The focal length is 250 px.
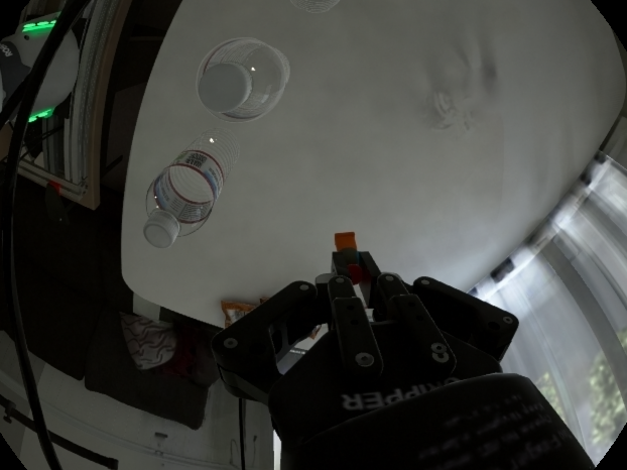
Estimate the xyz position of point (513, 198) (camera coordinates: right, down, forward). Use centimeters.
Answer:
(40.4, -7.5, 39.5)

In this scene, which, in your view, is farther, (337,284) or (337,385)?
(337,284)

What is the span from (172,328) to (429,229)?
1.265 metres

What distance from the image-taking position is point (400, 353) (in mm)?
77

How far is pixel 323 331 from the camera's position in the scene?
64.1 cm

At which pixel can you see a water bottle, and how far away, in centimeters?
(171, 190), 17.7 centimeters

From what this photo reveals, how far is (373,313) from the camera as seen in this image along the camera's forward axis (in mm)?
132

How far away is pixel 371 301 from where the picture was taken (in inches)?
5.38

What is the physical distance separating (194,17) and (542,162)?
62.9cm

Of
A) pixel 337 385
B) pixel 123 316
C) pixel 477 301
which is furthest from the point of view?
pixel 123 316

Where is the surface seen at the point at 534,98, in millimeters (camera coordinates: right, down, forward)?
(375, -231, 265)

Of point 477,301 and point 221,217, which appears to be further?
point 221,217

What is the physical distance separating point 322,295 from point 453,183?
1.184ft

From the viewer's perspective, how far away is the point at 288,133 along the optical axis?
31.7cm

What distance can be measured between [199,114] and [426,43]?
31.5 centimetres

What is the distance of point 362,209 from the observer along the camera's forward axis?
40.1 cm

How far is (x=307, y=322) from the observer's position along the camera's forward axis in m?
0.115

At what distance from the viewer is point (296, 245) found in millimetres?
443
